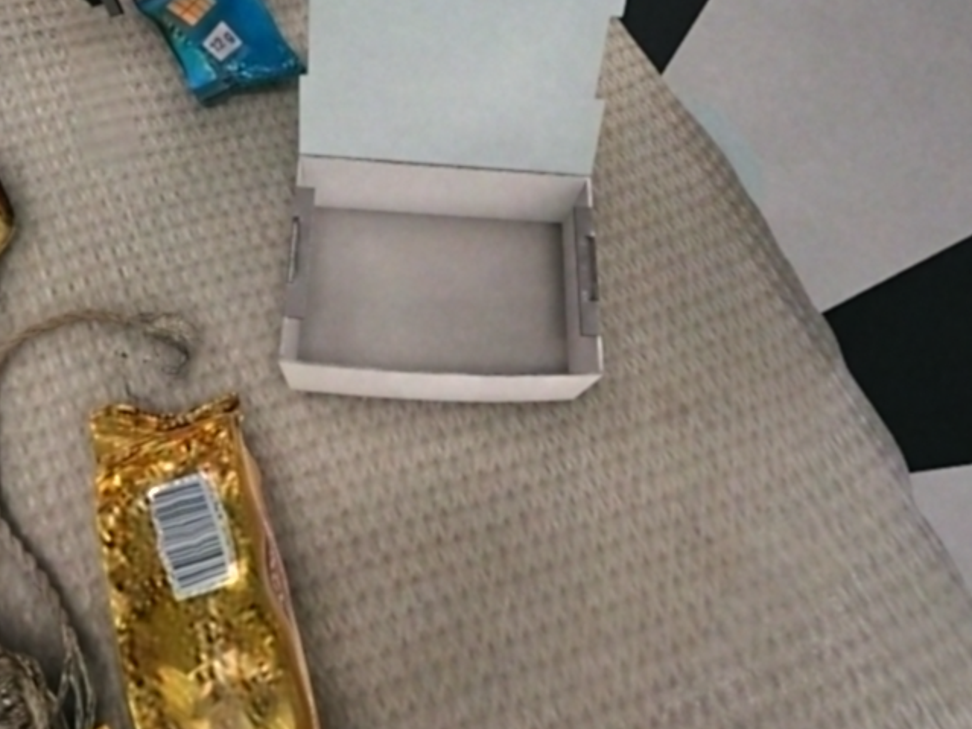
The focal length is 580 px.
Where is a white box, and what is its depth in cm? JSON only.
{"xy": [475, 58], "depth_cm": 23.8}
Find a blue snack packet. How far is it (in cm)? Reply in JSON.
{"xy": [221, 60], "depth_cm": 29.7}
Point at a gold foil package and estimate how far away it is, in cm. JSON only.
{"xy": [210, 553], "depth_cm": 19.1}
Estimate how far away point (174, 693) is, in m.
0.177
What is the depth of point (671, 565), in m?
0.249
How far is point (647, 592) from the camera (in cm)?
24.5
